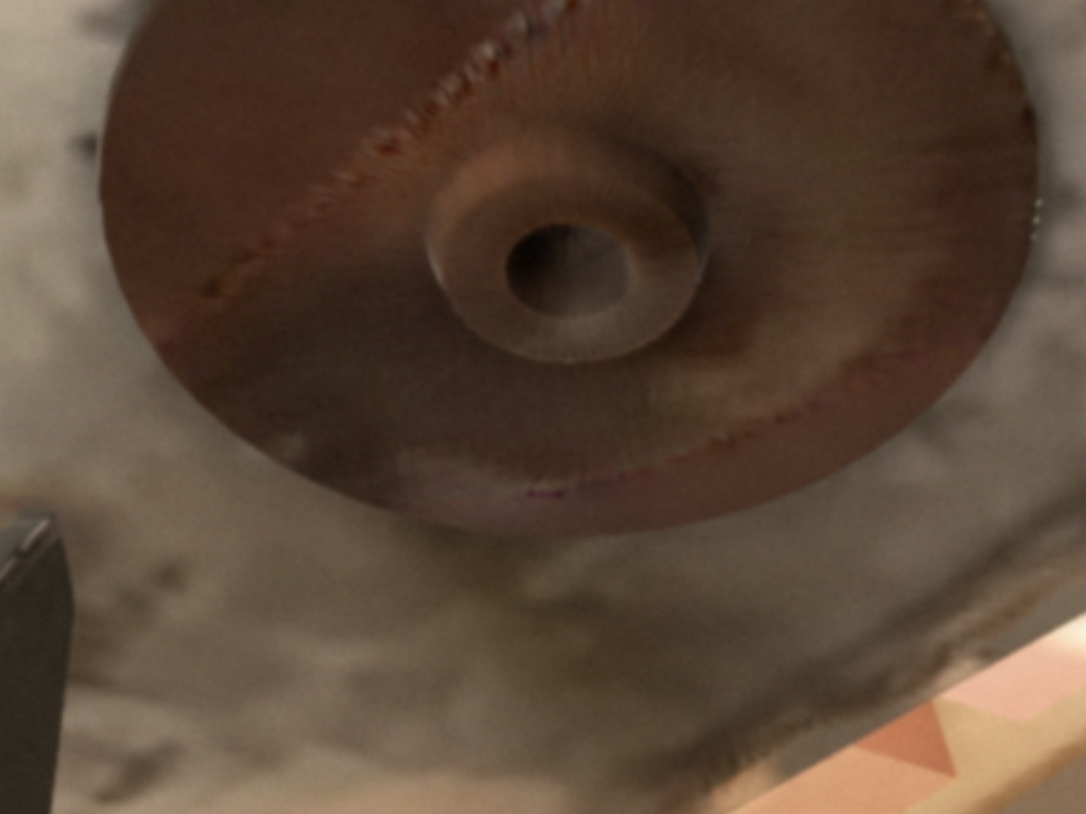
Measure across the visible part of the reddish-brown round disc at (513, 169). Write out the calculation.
Physical size ≈ 5.9 cm
Edge pixels: (97, 169), (1041, 169)
Apparent size = 1041 - 97 = 944 px
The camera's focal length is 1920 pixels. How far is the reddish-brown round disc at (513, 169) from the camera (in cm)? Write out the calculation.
Depth = focal length · physical size / apparent size = 1920 · 5.9 / 944 = 12.0 cm
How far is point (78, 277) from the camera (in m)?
0.131
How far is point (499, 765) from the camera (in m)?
0.170
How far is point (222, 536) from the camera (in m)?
0.149
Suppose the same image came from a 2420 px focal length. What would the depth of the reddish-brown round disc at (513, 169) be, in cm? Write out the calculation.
Depth = focal length · physical size / apparent size = 2420 · 5.9 / 944 = 15.1 cm
